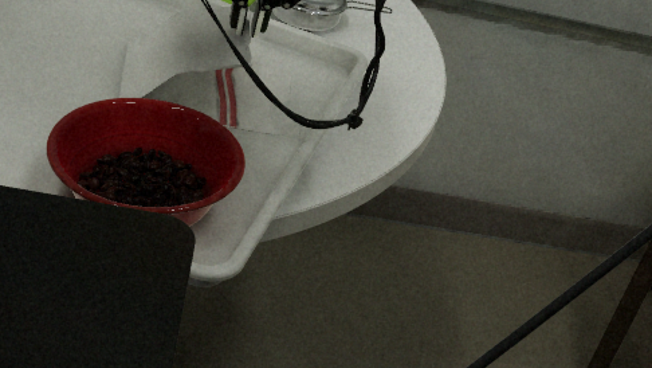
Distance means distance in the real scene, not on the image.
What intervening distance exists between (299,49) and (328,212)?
271 millimetres

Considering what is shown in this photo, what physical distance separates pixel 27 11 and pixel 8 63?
114mm

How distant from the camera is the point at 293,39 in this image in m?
1.095

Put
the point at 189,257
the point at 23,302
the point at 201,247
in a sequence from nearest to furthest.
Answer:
the point at 23,302, the point at 189,257, the point at 201,247

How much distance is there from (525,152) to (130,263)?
5.245 ft

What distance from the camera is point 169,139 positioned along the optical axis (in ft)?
2.806

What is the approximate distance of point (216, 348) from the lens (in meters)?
1.693

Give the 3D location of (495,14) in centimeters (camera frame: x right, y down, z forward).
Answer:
(32.8, -32.8, 179.9)

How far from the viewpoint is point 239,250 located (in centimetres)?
75.7

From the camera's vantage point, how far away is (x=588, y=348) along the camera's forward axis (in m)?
1.920

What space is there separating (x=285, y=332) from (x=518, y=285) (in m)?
0.572

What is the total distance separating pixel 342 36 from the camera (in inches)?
46.25

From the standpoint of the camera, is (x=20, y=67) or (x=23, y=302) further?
(x=20, y=67)

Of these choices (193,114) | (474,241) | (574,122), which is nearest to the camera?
(193,114)

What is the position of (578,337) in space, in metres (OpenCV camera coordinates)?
(0.531, 0.322, 1.941)

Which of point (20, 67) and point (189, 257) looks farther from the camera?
point (20, 67)

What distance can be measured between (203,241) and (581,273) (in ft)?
4.939

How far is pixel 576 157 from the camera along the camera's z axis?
2.023 meters

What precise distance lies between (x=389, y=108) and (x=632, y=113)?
107.0cm

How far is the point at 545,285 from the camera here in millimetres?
2058

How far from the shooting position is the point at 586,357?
189.6 cm

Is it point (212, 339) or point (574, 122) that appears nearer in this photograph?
point (212, 339)

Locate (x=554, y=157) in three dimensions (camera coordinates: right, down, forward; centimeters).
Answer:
(49.8, -5.7, 202.2)
